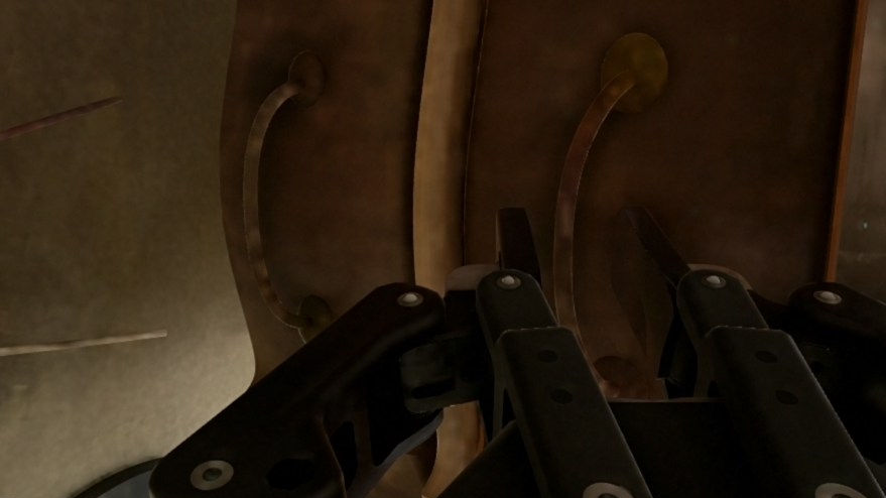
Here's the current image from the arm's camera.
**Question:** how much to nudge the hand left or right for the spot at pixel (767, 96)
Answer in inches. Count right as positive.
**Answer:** 1.9

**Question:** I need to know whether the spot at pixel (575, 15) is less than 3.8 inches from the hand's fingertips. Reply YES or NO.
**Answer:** YES

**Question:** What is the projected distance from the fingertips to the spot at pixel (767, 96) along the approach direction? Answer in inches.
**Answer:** 0.4

